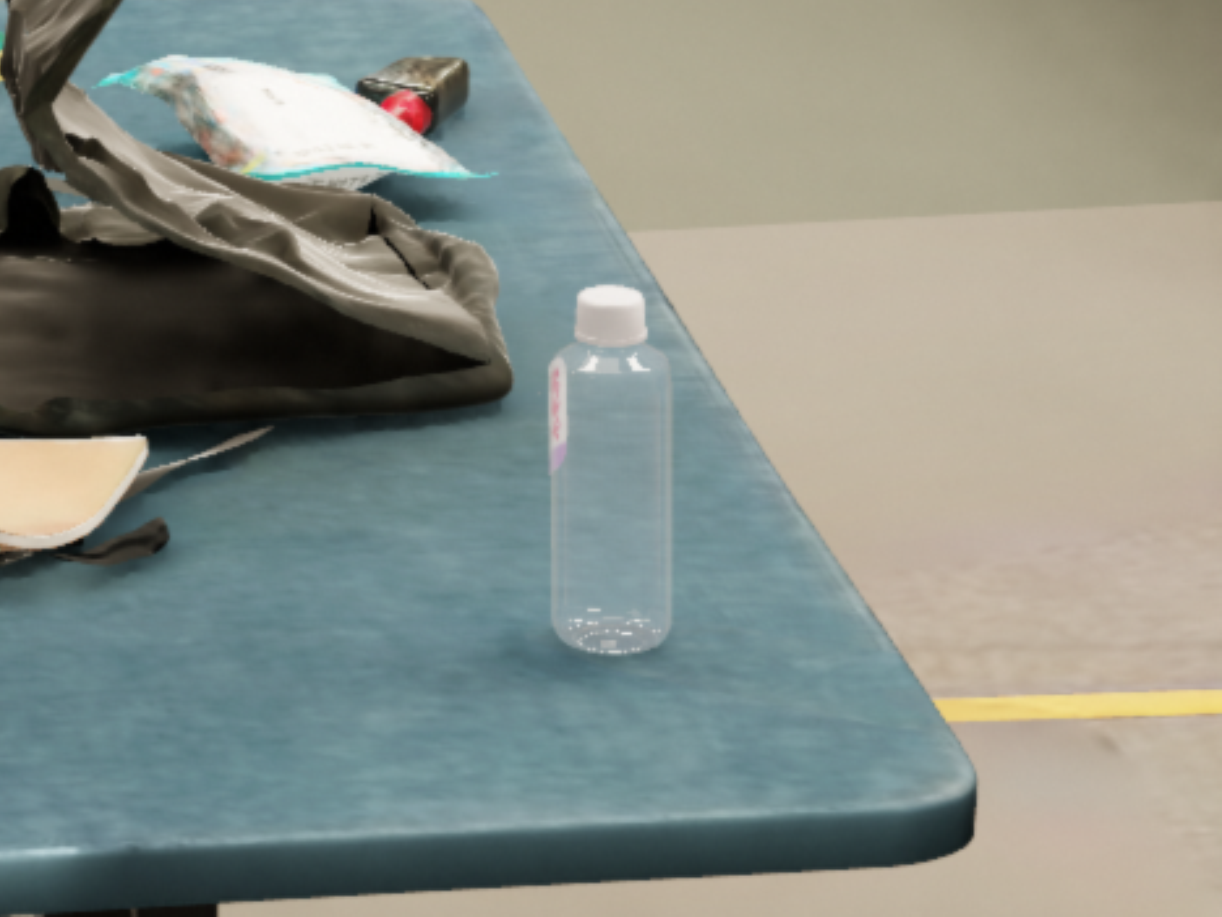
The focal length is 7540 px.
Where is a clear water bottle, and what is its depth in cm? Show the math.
Pixel: (591, 510)
Edge pixels: (609, 347), (609, 653)
Size in the image = 653 - 347 = 306 px
True size: about 15.4 cm
Distance from the camera = focal length * true size / size in the image = 7540 * 15.4 / 306 = 379.5 cm
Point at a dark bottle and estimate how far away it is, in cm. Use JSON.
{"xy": [450, 92], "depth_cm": 459.6}
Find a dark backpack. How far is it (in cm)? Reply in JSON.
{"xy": [178, 325], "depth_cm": 422.7}
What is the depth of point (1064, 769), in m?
5.711
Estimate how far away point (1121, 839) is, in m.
5.580
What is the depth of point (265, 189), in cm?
429.5
